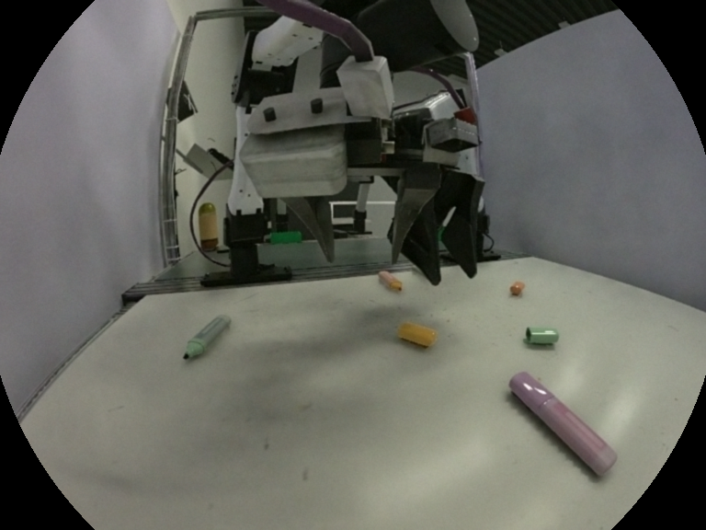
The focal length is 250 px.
From the viewpoint of this photo, the yellow orange pen cap at column 415, row 331 is 0.26 meters away.
From the lens, the purple pen cap at column 523, row 383 is about 0.16 meters away.
Between the green pen cap at column 538, row 335 and the spot at pixel column 531, row 387, the one that comes first in depth is the spot at pixel column 531, row 387.
The camera's distance to the bottle at column 204, row 222 is greater than its distance to the pink purple pen at column 562, row 415 by 0.69 meters.
